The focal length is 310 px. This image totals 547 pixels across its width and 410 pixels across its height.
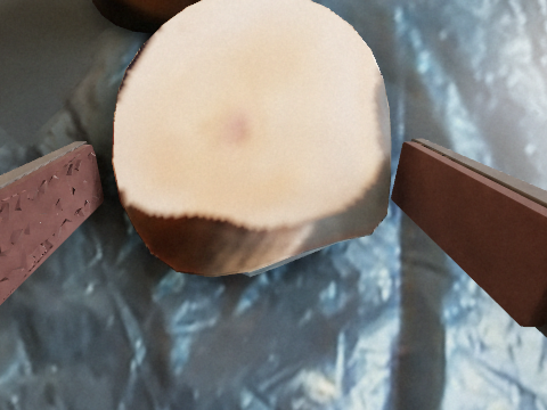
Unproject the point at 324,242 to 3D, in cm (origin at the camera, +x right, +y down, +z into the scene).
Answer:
(1.4, 1.0, 8.8)

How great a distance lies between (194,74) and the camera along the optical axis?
9.3 cm

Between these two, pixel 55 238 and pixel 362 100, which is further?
pixel 362 100

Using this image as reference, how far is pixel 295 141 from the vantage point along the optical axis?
3.62 inches

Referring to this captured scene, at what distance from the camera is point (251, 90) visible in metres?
0.094

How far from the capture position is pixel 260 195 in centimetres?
8.9

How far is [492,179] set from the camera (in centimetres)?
6.8

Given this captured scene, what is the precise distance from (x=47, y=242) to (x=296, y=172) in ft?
0.220

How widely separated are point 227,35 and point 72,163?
6.1 centimetres

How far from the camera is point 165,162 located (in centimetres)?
8.8

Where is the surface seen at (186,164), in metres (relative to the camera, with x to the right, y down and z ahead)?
(-0.026, -0.012, 0.088)

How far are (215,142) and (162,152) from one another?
16mm

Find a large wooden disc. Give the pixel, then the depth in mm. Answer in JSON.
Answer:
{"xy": [228, 111], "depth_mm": 92}

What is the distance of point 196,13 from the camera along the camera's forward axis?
0.317 ft

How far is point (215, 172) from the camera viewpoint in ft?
0.291

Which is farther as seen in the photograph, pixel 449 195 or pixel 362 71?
pixel 362 71

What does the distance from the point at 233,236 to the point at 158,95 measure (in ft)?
0.162
